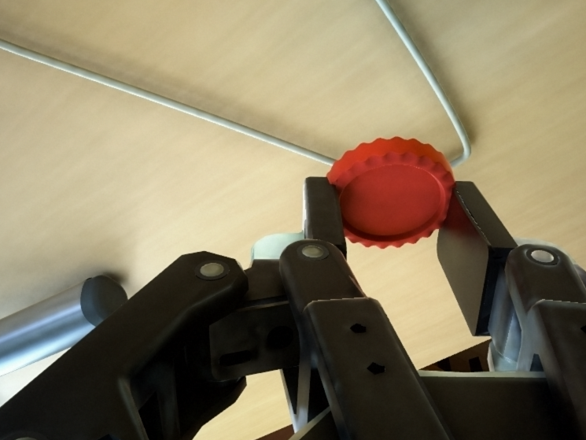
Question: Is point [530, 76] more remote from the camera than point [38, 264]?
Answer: No

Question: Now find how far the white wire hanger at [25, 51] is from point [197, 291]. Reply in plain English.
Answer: I get 87 mm.

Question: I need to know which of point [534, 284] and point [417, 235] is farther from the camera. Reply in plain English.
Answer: Point [417, 235] is the farther one.

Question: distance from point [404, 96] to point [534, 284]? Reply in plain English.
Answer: They're about 83 mm apart.

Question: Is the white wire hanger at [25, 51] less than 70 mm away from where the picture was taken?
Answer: No

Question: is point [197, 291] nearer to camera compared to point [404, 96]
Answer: Yes

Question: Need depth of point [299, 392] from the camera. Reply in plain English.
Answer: 113 mm or so.

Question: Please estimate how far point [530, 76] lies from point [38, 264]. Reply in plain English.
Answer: Approximately 173 mm.

